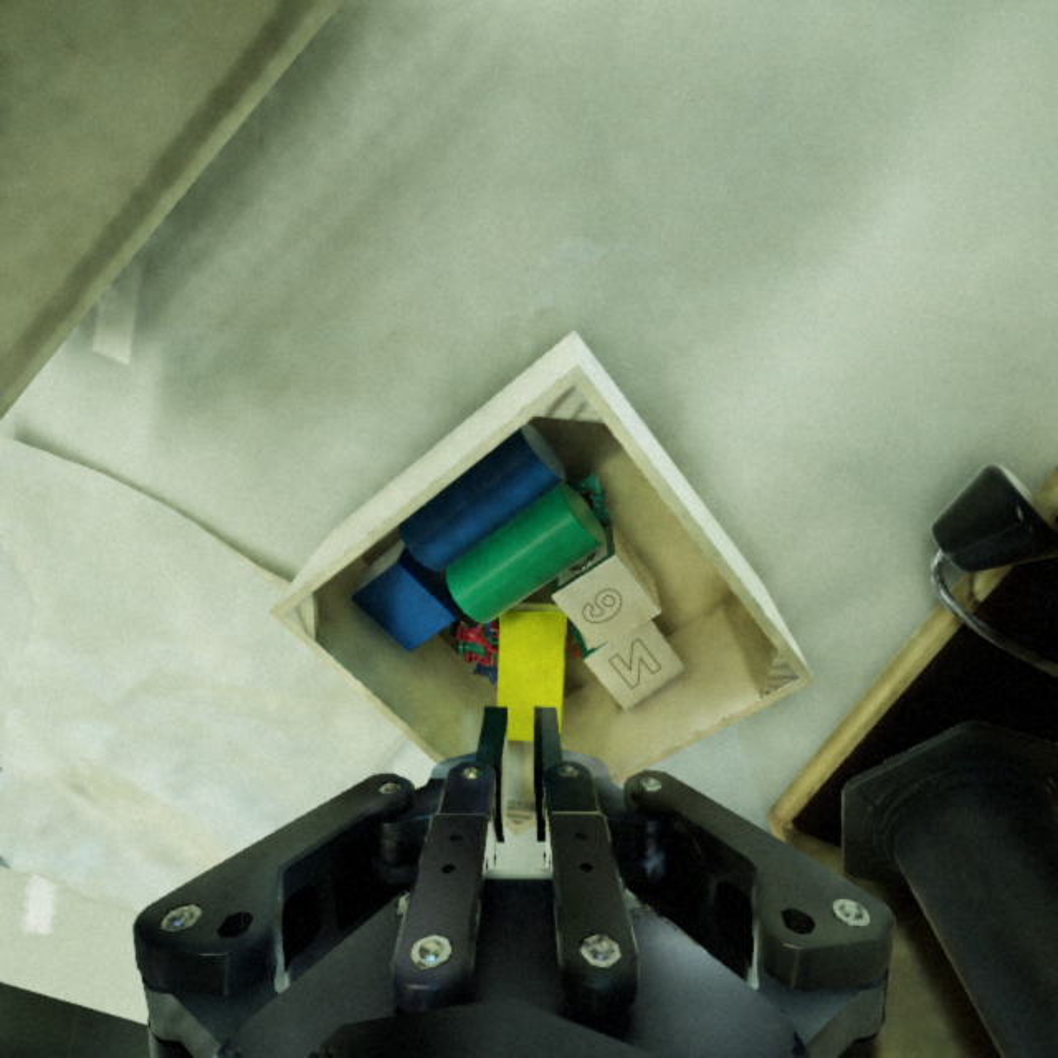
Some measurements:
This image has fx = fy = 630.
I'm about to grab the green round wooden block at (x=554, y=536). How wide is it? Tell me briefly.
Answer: Around 0.026 m, I'd say.
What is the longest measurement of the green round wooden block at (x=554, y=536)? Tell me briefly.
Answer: Roughly 0.060 m.
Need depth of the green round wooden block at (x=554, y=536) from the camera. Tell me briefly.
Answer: 0.219 m from the camera.
